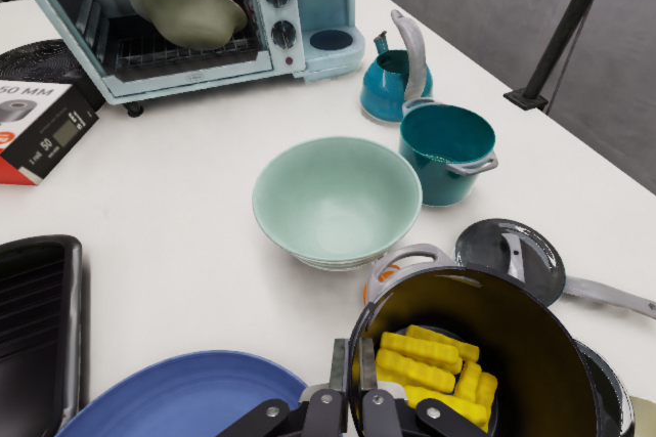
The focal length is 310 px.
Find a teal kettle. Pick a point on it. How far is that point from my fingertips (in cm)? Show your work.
Where the fingertips would meet: at (352, 359), depth ~ 15.8 cm
Teal kettle: at (389, 95), depth ~ 46.4 cm
Ahead = object depth - fingertip depth = 46.4 - 15.8 = 30.6 cm
Right of the fingertips ~ 5.4 cm
Down from the fingertips ~ -29.0 cm
Straight-line distance = sqrt(ahead**2 + right**2 + down**2) = sqrt(30.6**2 + 5.4**2 + (-29.0)**2) = 42.5 cm
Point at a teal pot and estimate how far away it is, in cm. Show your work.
Location: (433, 128)
Opposite edges: (424, 97), (469, 192)
Size in the image = sqrt((469 - 424)**2 + (192 - 97)**2) = 105 px
Actual size ~ 14.0 cm
Distance from the camera = focal length * actual size / size in the image = 310 * 14.0 / 105 = 41.3 cm
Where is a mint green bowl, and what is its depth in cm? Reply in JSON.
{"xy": [330, 178], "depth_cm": 37.7}
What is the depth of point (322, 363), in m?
0.296
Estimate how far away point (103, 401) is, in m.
0.249
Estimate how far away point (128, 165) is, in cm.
44.9
